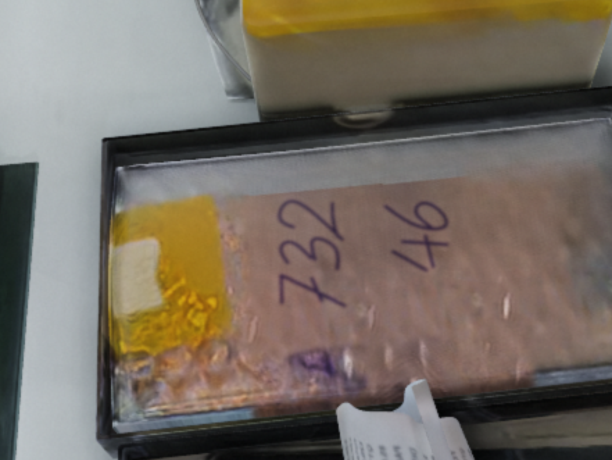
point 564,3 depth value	0.29 m
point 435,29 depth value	0.30 m
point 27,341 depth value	0.32 m
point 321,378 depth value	0.29 m
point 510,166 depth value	0.32 m
